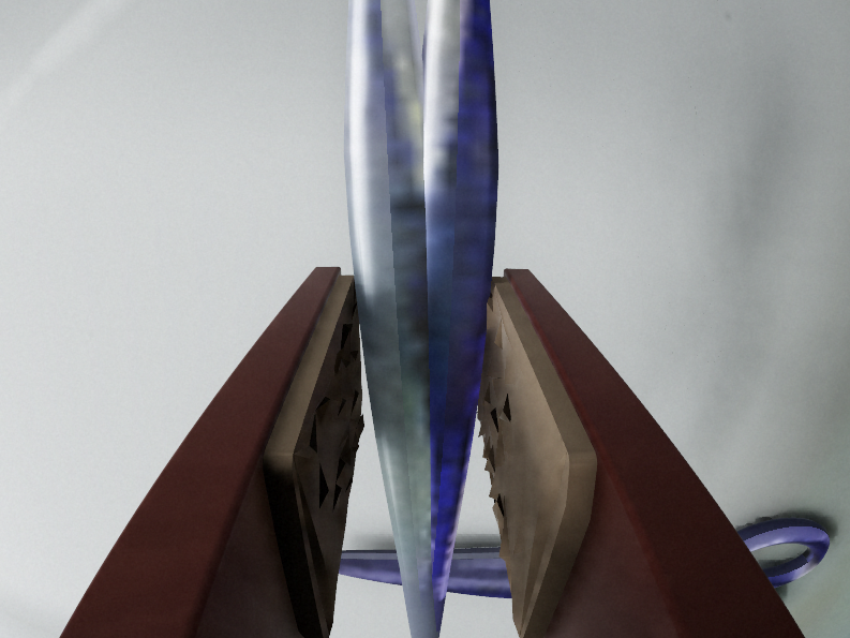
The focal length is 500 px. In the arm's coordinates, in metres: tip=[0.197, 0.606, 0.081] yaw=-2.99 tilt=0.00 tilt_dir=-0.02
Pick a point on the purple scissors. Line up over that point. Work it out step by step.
Purple scissors: at (804, 536)
Going straight down, the gripper lands at: (419, 242)
Gap right in the image ≈ 0.173 m
Gap up in the image ≈ -0.114 m
Image right, in the arm's axes = (cos(yaw), sin(yaw)) = (cos(-2.99), sin(-2.99)) = (-0.989, -0.151)
Image up, in the arm's axes = (-sin(yaw), cos(yaw)) = (0.151, -0.989)
Move = gap right × image right + gap up × image up = 0.173 × (-0.989, -0.151) + (-0.114) × (0.151, -0.989) = (-0.188, 0.087) m
Goal = tip + move = (0.197, 0.606) + (-0.188, 0.087) = (0.009, 0.693) m
Distance to move = √((-0.188)² + 0.087²) = 0.207 m
Lined up before moving (within 0.02 m)? 0.207 ≥ 0.02, so no
